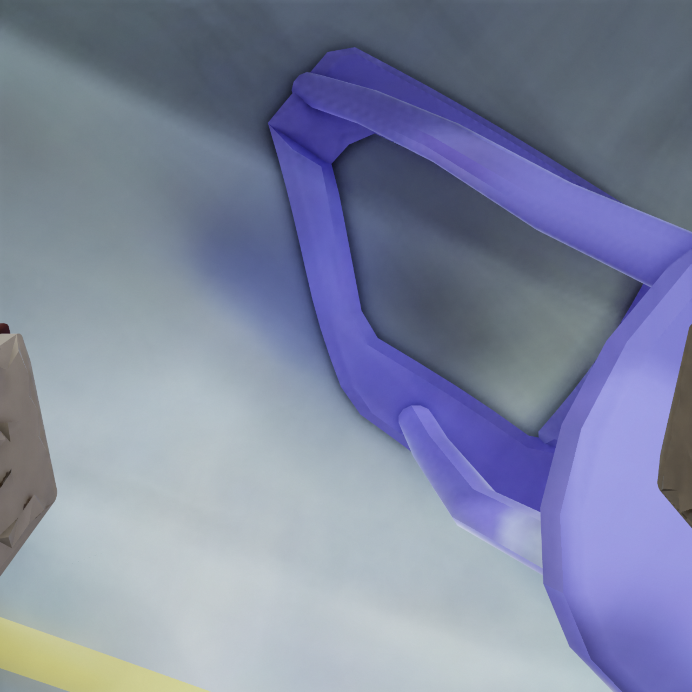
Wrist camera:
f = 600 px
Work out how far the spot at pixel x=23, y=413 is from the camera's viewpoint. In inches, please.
2.6 in.

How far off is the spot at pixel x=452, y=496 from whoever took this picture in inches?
19.5 in.

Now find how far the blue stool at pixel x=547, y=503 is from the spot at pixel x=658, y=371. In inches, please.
3.5 in.

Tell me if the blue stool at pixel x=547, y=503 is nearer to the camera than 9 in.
No.

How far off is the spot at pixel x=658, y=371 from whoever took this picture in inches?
11.7 in.

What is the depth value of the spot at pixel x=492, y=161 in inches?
17.5 in.

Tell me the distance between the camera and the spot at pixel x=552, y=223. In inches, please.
15.7 in.

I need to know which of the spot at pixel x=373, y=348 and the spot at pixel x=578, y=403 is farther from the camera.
The spot at pixel x=373, y=348.

